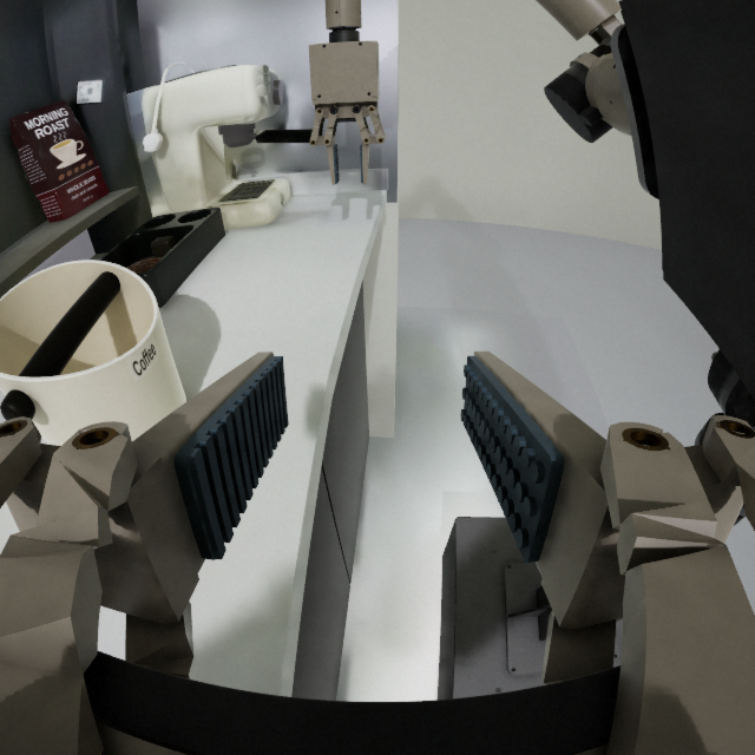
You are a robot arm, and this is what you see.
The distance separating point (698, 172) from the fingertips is 28 cm.
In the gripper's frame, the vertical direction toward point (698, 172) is up.
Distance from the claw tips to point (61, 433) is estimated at 25 cm.
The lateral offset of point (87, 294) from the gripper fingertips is 23 cm to the left.
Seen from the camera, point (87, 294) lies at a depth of 25 cm.
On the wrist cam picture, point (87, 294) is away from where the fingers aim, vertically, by 2 cm up.
